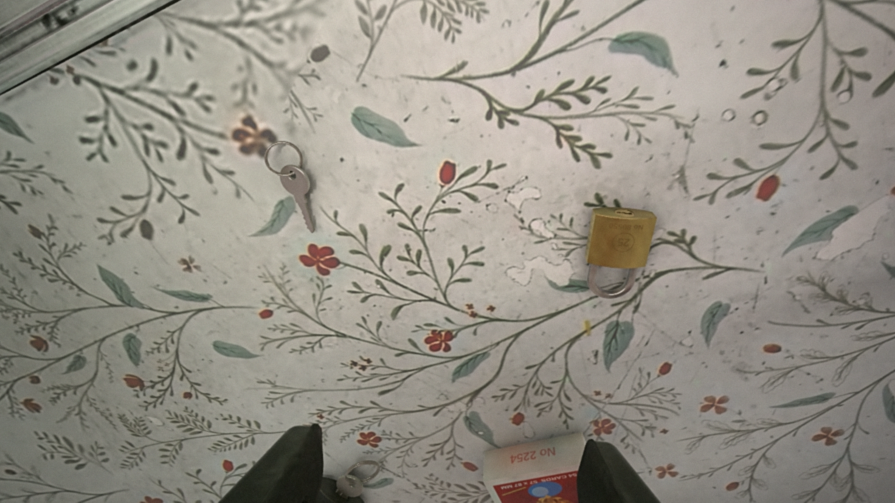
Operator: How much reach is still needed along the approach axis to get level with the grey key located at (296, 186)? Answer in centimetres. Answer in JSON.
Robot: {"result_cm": 11.6}
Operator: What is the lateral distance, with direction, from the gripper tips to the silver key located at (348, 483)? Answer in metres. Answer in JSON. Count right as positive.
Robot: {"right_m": -0.068}
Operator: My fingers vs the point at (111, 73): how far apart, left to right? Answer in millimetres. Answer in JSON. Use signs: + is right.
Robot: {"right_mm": -149}
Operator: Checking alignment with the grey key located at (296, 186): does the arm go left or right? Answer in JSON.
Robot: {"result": "left"}
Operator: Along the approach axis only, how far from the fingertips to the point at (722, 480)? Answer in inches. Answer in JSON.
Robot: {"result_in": 4.1}
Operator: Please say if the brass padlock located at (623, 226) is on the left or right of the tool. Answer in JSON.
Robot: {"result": "right"}
